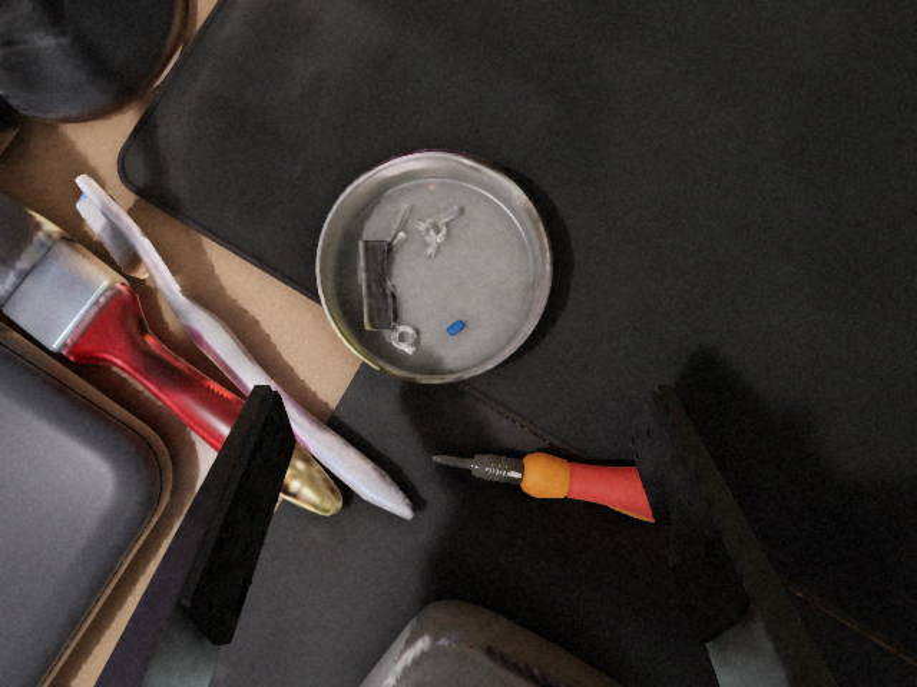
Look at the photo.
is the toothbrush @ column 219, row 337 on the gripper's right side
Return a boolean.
false
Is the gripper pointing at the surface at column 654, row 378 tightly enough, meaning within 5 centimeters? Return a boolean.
false
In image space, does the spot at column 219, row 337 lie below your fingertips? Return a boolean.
false
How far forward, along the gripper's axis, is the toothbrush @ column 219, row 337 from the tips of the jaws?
about 5.0 centimeters
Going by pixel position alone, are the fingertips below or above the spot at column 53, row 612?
above
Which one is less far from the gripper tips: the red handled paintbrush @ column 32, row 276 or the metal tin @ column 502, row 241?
the metal tin
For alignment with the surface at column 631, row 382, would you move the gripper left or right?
right
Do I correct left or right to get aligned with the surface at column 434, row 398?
left
